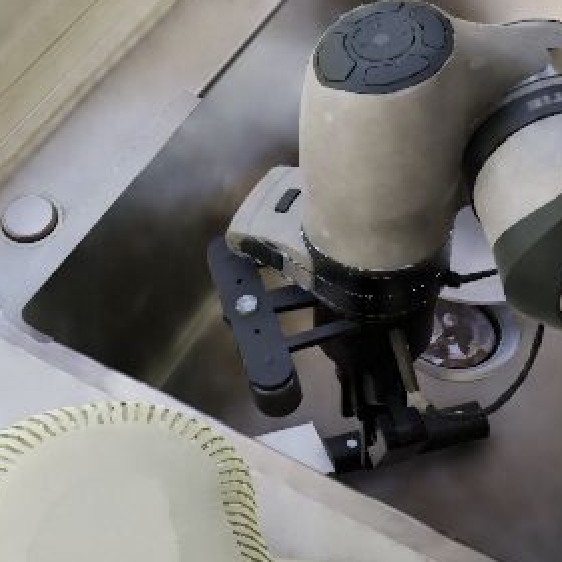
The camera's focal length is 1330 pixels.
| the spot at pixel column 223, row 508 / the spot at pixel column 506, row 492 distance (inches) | 16 |
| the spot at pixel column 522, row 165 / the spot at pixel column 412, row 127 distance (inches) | 2 |
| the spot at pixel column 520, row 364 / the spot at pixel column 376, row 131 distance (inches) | 16 |
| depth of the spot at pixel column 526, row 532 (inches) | 37 |
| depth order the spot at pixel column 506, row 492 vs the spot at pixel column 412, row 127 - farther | spot at pixel column 506, row 492 |
